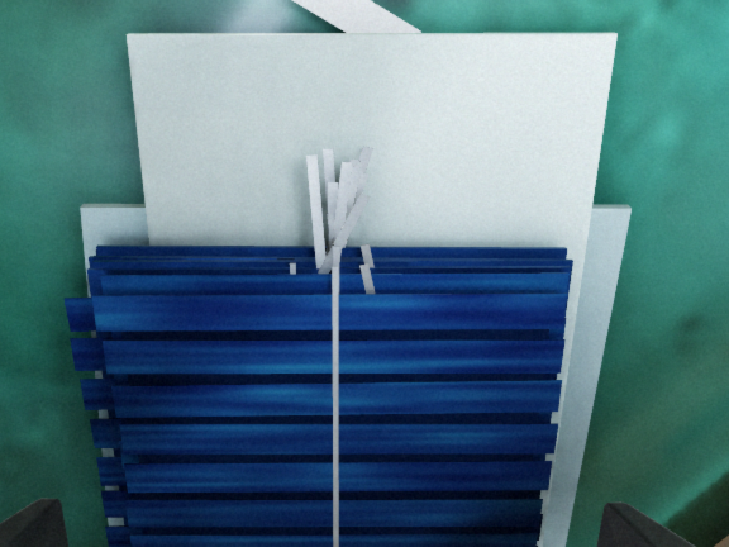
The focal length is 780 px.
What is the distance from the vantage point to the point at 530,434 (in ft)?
0.39

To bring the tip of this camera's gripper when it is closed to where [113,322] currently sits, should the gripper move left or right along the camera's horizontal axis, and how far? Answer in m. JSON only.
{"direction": "left", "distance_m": 0.030}

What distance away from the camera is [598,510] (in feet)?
0.48

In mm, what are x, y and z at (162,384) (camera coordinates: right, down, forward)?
(-29, 16, 113)

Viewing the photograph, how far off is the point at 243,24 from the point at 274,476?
0.07 meters

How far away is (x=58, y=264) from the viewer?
122 mm

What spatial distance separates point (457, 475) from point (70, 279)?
68 millimetres

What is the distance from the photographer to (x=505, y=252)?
0.378 ft

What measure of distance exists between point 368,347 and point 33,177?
56mm

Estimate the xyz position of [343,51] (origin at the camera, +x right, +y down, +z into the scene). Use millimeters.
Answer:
(-3, -30, 106)

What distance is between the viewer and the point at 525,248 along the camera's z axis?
4.54 inches

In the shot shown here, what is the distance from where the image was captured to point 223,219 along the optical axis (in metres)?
0.12

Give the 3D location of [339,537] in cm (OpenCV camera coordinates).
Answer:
(-0.4, 4.2, 12.5)

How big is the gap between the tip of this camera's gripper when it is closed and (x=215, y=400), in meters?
0.03

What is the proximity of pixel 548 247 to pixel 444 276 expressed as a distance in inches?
0.69

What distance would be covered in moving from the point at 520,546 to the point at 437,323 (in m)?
0.04

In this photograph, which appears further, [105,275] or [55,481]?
[55,481]

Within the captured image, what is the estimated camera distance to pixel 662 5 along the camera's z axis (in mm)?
110

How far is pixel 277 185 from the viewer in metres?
0.11

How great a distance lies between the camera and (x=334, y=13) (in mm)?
106

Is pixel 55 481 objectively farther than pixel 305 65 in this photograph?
Yes

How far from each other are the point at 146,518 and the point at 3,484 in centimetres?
3.6

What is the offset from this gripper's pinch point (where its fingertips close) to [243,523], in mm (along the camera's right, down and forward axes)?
(-14, 2, 10)
